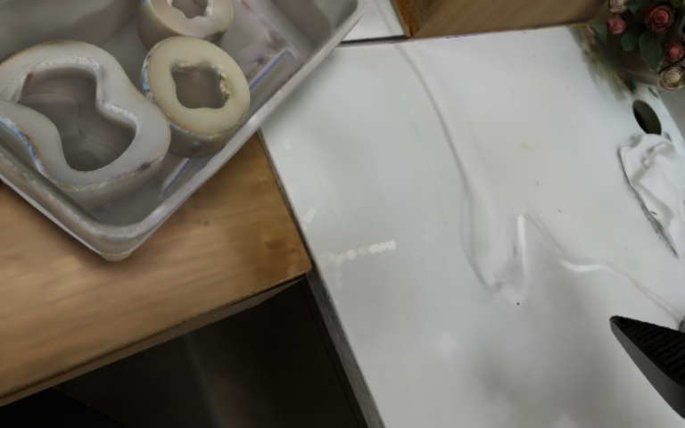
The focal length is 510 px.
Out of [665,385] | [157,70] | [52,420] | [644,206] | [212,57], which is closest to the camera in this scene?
[665,385]

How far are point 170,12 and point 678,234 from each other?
0.55 metres

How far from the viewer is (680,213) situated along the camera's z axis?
1.865 ft

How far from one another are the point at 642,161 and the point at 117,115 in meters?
0.54

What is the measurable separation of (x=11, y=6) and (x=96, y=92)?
0.173 feet

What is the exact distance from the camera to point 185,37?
311mm

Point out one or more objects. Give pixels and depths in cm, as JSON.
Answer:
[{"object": "cream silicone mold", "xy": [180, 119], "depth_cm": 29.3}, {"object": "white silicone mold", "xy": [152, 122], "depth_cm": 28.1}]

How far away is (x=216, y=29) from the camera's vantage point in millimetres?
323

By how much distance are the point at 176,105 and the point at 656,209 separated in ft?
1.68

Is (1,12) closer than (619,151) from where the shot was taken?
Yes

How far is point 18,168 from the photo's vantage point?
0.22 metres

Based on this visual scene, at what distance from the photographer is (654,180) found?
562mm

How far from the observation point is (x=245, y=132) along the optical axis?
28.2cm

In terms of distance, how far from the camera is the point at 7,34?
258mm

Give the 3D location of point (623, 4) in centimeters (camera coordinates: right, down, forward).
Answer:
(31.1, -23.3, 56.8)

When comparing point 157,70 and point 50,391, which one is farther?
point 50,391

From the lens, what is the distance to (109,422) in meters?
0.66

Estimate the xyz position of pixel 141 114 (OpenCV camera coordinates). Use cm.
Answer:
(-11.0, -5.4, 28.0)
